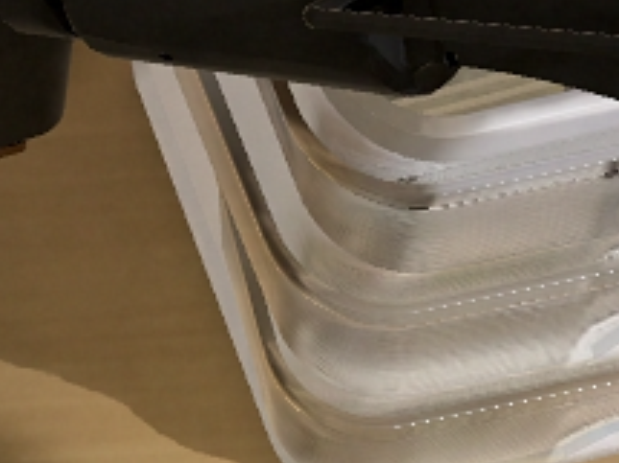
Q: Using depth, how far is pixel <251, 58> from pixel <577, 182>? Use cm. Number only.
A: 30
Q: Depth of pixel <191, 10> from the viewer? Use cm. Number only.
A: 171
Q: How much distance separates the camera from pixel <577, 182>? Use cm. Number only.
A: 200
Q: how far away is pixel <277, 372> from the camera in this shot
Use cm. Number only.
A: 211
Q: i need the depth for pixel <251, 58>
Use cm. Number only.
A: 171
